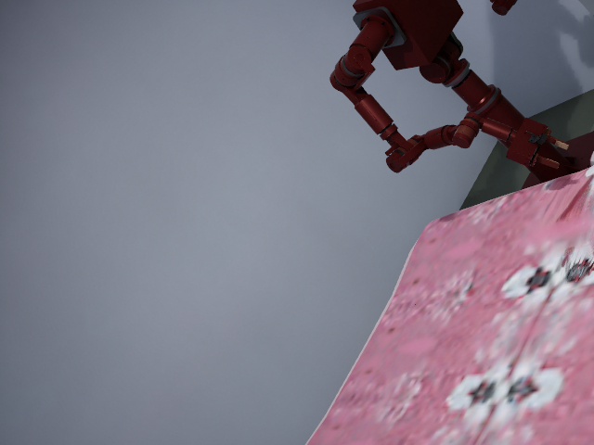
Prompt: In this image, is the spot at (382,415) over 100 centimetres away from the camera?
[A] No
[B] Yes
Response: B

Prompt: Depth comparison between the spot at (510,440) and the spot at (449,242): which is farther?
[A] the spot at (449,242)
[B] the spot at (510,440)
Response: A

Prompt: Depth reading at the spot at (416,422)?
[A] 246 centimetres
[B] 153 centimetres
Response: A

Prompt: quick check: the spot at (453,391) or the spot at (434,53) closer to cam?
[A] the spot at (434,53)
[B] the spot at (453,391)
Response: B

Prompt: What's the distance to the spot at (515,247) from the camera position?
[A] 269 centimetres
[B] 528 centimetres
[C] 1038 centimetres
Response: A

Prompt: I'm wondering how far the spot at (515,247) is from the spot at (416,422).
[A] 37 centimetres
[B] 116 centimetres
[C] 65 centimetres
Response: C

